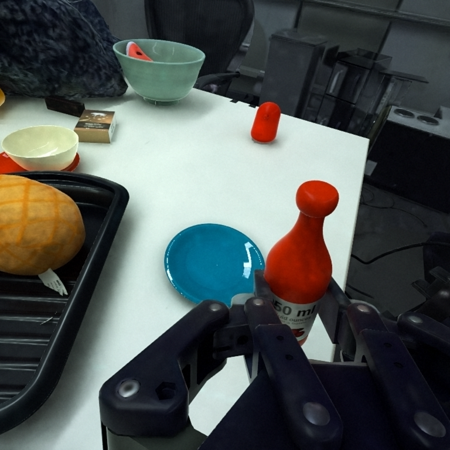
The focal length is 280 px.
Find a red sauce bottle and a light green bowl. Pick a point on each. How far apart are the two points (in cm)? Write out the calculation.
Red sauce bottle: at (294, 270), depth ≈ 13.0 cm
Light green bowl: at (152, 82), depth ≈ 49.9 cm
Offset in the image plane ≈ 31.6 cm
Depth offset = 49.9 − 13.0 = 36.9 cm
Distance = √(offset in the image plane² + depth offset²) = √(31.6² + 36.9²) = 48.6 cm
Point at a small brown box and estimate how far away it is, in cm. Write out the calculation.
Position in the image: (99, 123)
Edges: (75, 125), (114, 127)
Size in pixels = √((114 − 75)² + (127 − 125)²) = 39 px
Actual size ≈ 5.8 cm
Distance = focal length × actual size / size in pixels = 280 × 5.8 / 39 = 41.6 cm
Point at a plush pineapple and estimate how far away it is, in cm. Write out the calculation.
Position in the image: (38, 246)
Edges: (21, 274), (49, 185)
Size in pixels = √((49 − 21)² + (274 − 185)²) = 93 px
Actual size ≈ 7.5 cm
Distance = focal length × actual size / size in pixels = 280 × 7.5 / 93 = 22.6 cm
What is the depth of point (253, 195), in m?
0.379
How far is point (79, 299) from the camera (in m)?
0.207
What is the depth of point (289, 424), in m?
0.066
